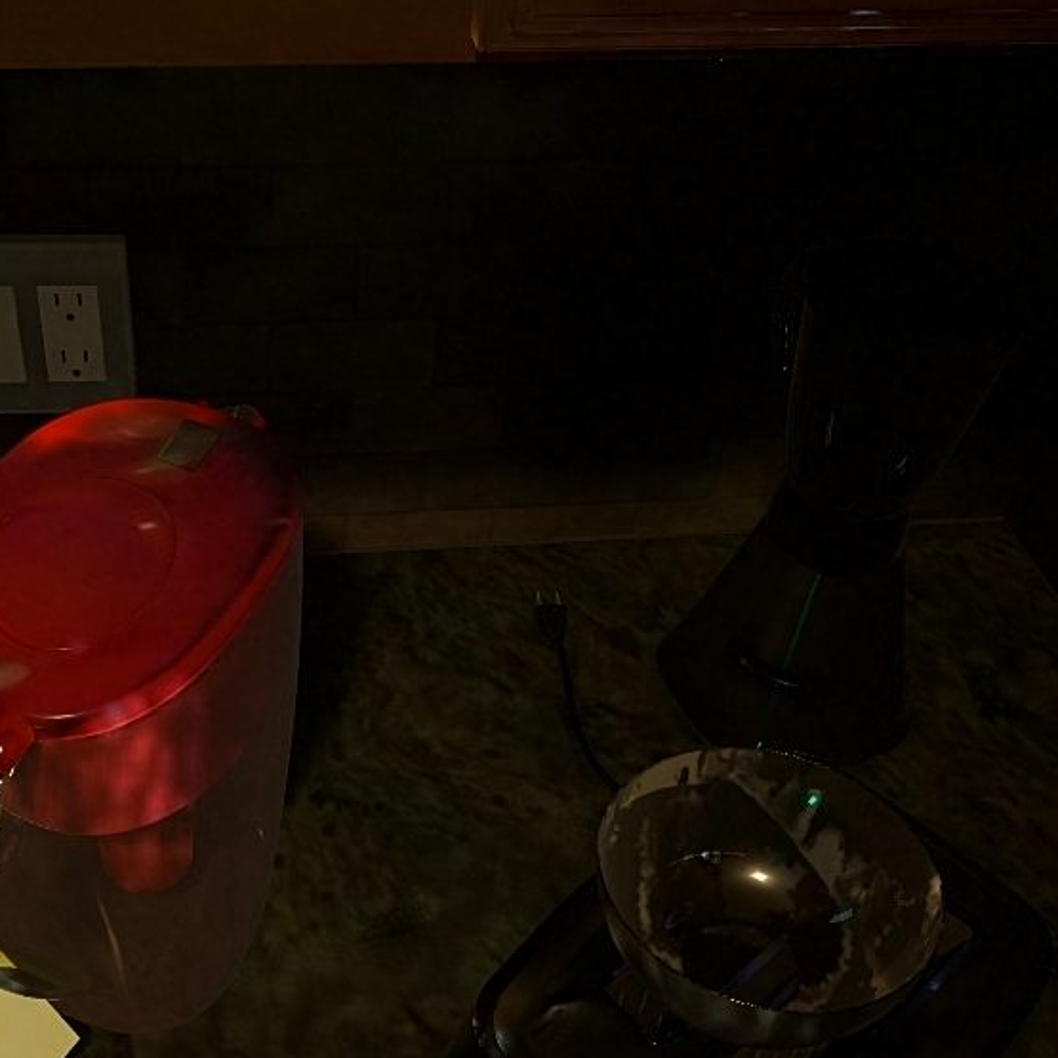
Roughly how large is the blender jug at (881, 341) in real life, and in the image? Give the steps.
Physical size ≈ 14.3 cm
Edge pixels: (793, 487), (939, 246)
Apparent size = √((939 - 793)² + (487 - 246)²) = 282 px
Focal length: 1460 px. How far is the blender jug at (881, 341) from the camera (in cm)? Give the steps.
Depth = focal length · physical size / apparent size = 1460 · 14.3 / 282 = 74.0 cm
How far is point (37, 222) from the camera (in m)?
0.81
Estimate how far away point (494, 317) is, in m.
0.89
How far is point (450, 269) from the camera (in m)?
0.86
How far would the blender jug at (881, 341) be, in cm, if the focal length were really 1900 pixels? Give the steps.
Depth = focal length · physical size / apparent size = 1900 · 14.3 / 282 = 96.3 cm
